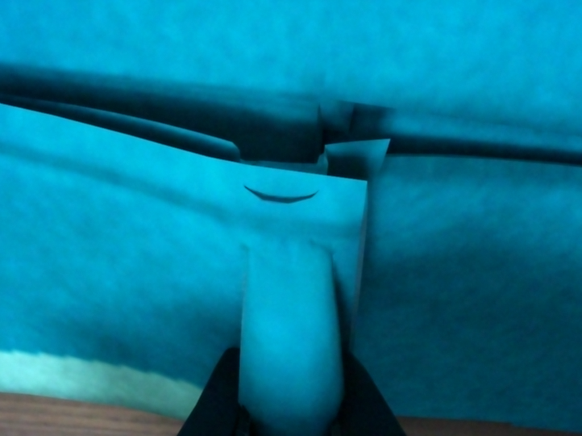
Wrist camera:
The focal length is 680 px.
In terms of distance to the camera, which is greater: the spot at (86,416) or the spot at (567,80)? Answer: spot at (86,416)
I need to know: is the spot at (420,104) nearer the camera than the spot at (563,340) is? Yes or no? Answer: Yes.
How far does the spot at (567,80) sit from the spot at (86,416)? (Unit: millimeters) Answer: 144
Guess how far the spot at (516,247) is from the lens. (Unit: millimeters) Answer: 118
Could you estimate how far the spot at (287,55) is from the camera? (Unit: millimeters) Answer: 100
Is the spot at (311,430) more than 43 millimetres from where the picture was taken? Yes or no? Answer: Yes.
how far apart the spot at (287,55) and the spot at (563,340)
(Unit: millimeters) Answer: 85
